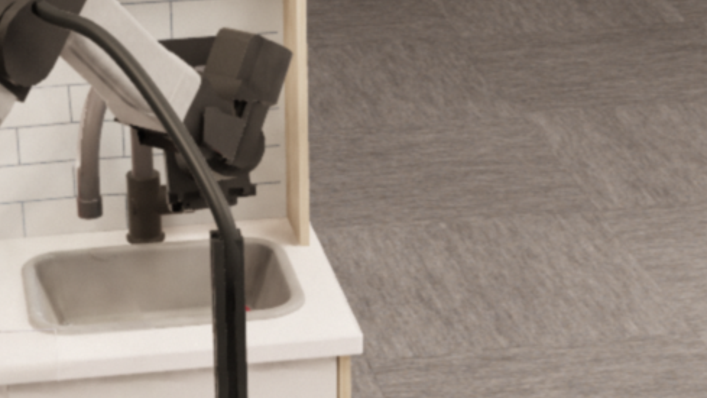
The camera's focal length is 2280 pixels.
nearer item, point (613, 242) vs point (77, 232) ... point (77, 232)
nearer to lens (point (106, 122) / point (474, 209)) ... point (106, 122)
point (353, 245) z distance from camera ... 12.4 ft
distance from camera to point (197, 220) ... 7.2 ft
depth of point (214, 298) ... 4.9 ft
